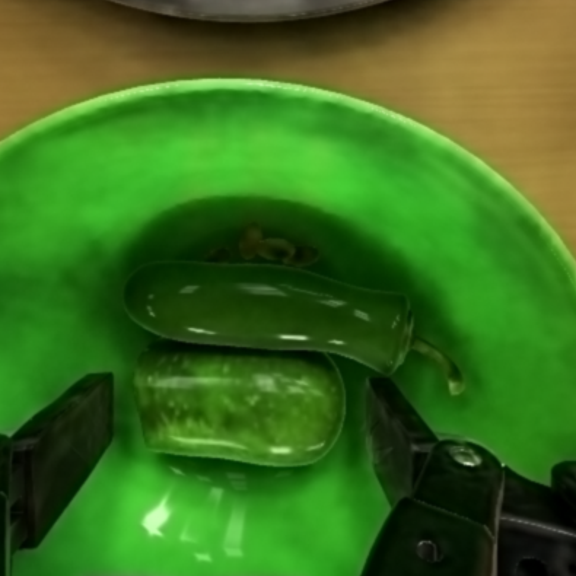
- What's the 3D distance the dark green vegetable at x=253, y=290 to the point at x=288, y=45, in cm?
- 8.4 cm.
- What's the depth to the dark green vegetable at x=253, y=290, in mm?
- 110 mm.
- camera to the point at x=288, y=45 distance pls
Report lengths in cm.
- 11.3 cm.
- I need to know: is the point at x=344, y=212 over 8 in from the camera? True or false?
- False.
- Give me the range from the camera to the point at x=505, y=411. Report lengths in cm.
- 10.8 cm.
